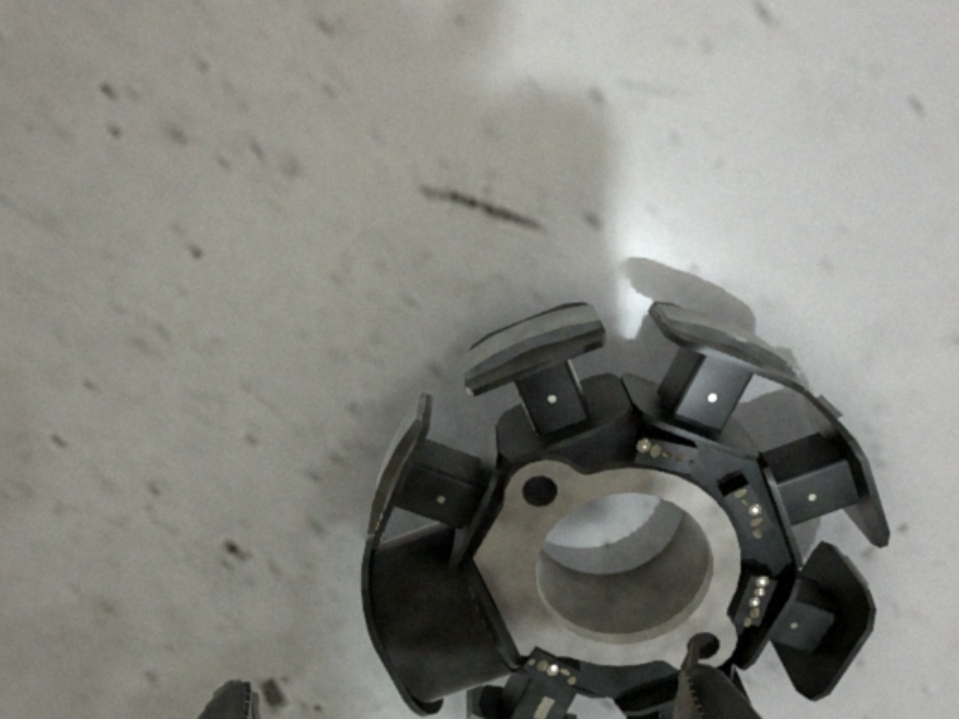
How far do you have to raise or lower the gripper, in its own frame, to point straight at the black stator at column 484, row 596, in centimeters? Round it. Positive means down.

2

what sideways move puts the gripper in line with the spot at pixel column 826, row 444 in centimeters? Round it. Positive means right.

6

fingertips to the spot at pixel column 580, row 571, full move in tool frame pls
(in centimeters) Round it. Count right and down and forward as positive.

2, 3, 5

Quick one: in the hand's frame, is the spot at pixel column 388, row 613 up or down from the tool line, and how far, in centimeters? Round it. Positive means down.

2

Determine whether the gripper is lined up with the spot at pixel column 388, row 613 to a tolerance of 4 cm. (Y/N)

Y

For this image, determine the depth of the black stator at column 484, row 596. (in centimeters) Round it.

13

